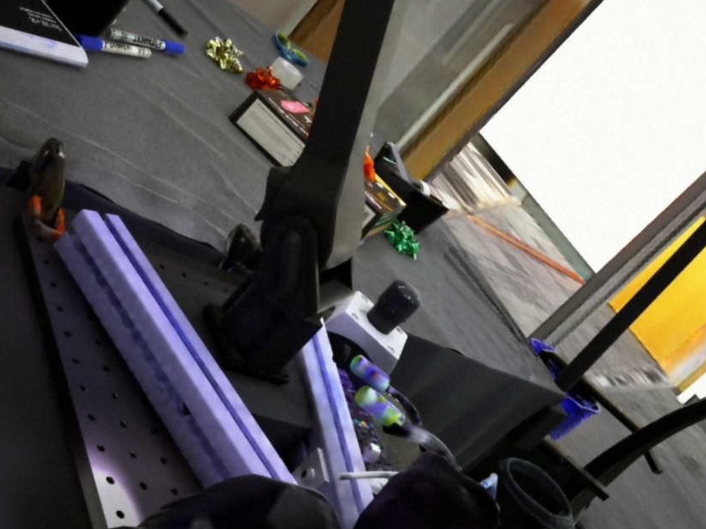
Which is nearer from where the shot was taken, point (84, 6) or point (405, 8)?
point (405, 8)

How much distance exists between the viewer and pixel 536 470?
145.8cm

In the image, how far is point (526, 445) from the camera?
1.51 m

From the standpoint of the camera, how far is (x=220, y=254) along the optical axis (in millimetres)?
974

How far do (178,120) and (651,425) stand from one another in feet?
2.94

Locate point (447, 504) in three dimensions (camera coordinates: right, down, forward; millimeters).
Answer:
(65, 166, 685)

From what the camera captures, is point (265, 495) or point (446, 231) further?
point (446, 231)

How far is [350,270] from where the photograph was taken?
77.4 centimetres

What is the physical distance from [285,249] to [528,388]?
31.49 inches

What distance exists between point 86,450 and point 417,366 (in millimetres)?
701

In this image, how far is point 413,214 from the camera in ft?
5.02

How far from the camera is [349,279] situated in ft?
2.54

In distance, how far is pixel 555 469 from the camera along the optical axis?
2024mm

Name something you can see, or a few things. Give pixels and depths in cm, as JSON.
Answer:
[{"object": "flat rectangular box", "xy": [0, 0], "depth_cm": 103.9}, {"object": "tape roll", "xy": [287, 75], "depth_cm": 166.3}, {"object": "marker", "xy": [111, 33], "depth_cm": 123.3}, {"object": "gold bow", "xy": [221, 49], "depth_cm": 150.6}]

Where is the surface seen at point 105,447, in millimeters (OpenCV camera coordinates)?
(-157, 116, 630)

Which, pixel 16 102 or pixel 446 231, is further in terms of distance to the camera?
pixel 446 231

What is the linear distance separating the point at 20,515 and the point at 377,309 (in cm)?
48.1

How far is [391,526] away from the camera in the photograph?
0.63 m
